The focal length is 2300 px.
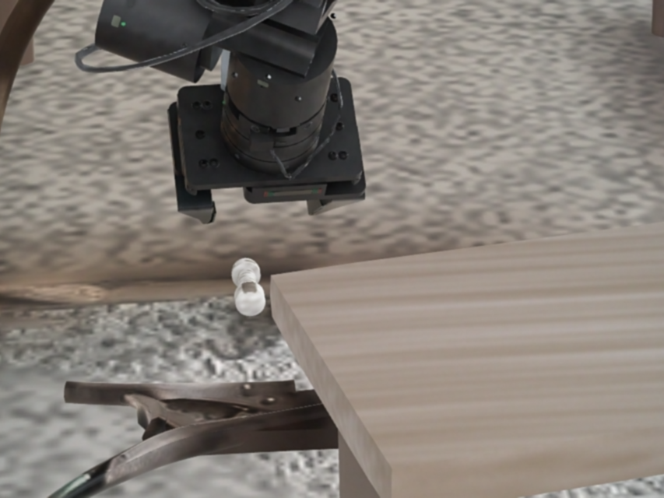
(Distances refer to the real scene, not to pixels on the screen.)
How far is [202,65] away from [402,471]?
399mm

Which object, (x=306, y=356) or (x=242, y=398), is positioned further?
(x=242, y=398)

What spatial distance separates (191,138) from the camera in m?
1.321

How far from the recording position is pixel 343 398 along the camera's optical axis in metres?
0.974

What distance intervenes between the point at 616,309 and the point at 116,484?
0.340 meters

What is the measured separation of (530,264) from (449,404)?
148mm

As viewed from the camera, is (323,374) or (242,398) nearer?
(323,374)

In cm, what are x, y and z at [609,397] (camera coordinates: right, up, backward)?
(11.6, -6.2, -96.2)

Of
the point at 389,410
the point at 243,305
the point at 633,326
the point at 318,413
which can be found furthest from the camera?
the point at 243,305

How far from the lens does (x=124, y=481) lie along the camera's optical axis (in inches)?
49.46

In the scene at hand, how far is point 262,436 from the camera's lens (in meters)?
1.293

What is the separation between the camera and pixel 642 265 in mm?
1084

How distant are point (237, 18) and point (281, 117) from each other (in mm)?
62

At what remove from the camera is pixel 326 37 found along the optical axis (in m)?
1.239

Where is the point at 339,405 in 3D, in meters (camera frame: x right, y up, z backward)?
(0.003, -0.067, -0.981)

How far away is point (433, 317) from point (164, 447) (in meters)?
0.282

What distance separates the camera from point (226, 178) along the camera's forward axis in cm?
131.2

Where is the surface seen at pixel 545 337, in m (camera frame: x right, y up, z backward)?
(0.094, -0.039, -1.016)

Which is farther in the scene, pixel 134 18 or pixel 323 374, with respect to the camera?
pixel 134 18

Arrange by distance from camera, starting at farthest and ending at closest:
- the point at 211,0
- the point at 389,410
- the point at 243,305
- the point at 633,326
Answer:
the point at 243,305 > the point at 211,0 > the point at 633,326 > the point at 389,410

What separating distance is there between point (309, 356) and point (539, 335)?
10.2 cm

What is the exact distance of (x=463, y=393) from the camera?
0.968 m

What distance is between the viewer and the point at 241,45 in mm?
1227
